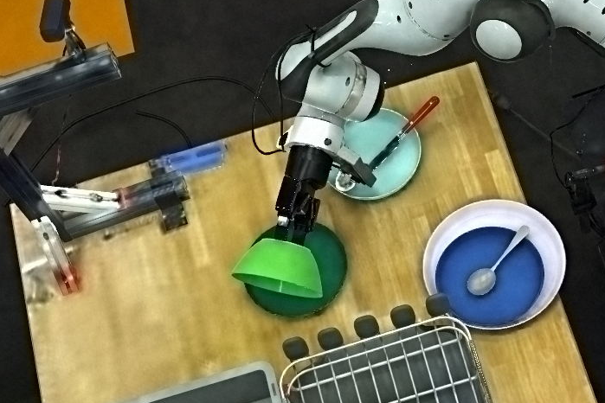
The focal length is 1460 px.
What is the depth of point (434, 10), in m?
2.169
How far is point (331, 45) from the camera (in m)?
2.282
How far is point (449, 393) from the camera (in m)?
2.391
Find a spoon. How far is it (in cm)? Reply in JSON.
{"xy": [482, 278], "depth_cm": 248.9}
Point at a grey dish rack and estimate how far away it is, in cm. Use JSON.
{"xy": [361, 392], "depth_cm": 241.5}
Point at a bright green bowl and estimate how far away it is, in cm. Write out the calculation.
Position in the image: (290, 259)
Edge pixels: (241, 257), (319, 274)
Size in the image = sqrt((319 - 241)**2 + (274 - 257)**2) = 80 px
Real size ~ 13.2 cm
Distance = focal length * real size / size in the image = 1460 * 13.2 / 80 = 240.9 cm
